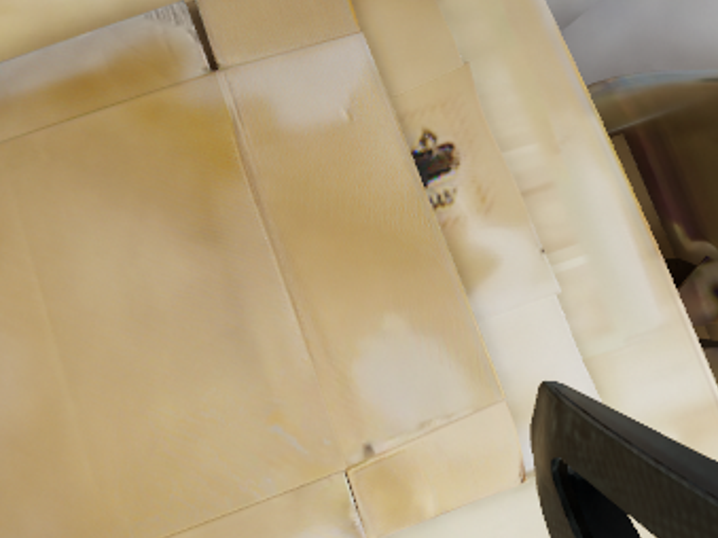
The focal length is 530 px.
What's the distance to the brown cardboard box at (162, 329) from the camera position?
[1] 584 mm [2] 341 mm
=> [2] 341 mm
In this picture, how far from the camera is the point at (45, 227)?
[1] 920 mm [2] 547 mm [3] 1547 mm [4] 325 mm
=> [4] 325 mm
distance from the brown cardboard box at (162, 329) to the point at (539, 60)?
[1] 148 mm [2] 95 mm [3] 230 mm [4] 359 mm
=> [4] 359 mm
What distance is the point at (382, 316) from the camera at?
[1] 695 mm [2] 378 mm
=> [2] 378 mm
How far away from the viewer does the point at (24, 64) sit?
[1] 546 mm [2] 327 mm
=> [2] 327 mm
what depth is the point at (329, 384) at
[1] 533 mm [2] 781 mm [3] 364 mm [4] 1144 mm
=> [3] 364 mm
